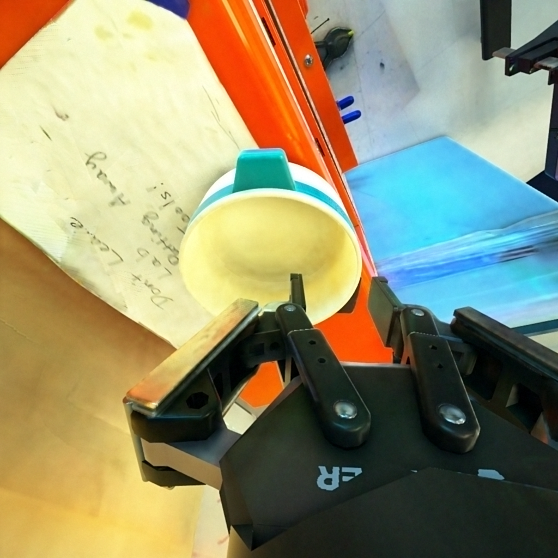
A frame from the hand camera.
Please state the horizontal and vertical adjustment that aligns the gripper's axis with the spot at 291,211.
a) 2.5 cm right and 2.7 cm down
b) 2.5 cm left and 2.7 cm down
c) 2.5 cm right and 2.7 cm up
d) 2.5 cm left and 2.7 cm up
d) 2.5 cm left and 2.7 cm up
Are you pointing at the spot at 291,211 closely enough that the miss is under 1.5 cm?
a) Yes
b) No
b) No
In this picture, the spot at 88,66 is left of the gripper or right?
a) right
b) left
b) left
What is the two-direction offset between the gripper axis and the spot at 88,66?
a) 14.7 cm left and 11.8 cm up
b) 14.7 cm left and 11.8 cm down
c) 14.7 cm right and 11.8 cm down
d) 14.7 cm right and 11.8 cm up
a) 14.7 cm left and 11.8 cm up
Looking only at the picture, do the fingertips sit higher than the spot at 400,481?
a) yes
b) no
a) yes
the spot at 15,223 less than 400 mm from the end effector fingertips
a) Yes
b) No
a) Yes
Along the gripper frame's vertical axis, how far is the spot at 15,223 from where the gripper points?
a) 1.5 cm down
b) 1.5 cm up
b) 1.5 cm up
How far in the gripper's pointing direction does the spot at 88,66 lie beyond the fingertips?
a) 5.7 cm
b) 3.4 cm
a) 5.7 cm
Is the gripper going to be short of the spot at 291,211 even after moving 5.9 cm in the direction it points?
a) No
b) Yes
b) Yes
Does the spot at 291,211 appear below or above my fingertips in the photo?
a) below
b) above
b) above
